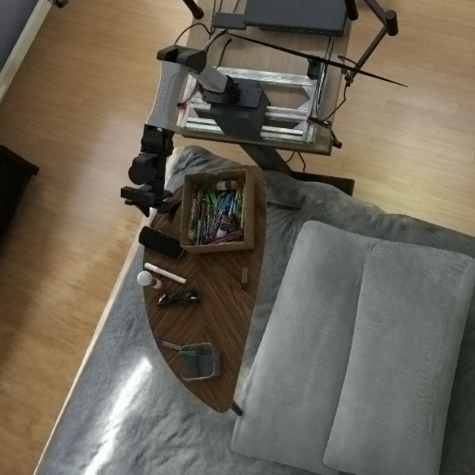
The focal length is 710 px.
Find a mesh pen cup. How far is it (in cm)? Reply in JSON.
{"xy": [211, 363], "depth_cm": 210.9}
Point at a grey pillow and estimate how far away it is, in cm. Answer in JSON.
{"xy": [396, 360], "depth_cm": 221.8}
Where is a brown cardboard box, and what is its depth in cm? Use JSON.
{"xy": [185, 222], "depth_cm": 218.6}
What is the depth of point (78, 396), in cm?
270.6
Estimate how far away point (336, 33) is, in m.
2.496
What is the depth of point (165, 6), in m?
3.668
